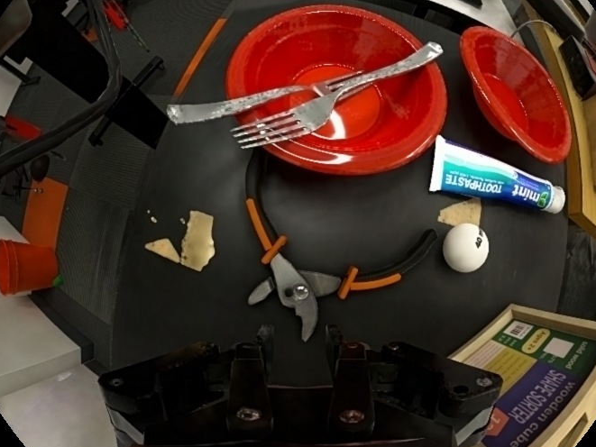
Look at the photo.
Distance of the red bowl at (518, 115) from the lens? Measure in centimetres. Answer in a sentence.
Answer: The distance from the camera to the red bowl at (518, 115) comes out to 19.8 centimetres.
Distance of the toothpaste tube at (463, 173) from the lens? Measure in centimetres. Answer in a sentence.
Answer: The distance from the camera to the toothpaste tube at (463, 173) comes out to 17.7 centimetres.
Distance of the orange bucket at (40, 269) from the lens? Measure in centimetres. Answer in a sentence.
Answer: The distance from the camera to the orange bucket at (40, 269) comes out to 83.1 centimetres.
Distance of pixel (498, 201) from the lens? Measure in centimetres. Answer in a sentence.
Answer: The distance from the camera to pixel (498, 201) comes out to 19.1 centimetres.
